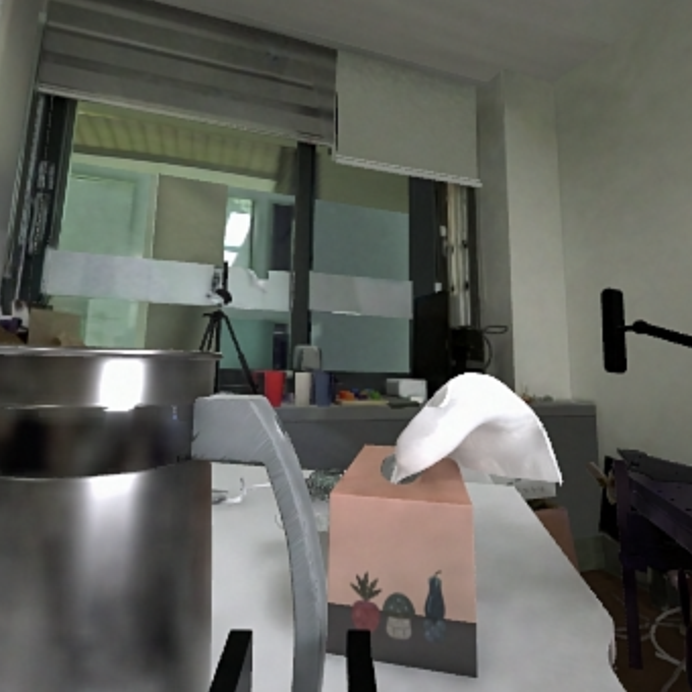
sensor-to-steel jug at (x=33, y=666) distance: 120 millimetres
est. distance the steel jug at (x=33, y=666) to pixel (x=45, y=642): 6 millimetres
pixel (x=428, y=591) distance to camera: 371 millimetres
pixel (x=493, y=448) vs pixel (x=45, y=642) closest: pixel (x=45, y=642)
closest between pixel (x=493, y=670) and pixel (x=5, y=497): pixel (x=5, y=497)
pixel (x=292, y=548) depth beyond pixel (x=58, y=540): 29 millimetres
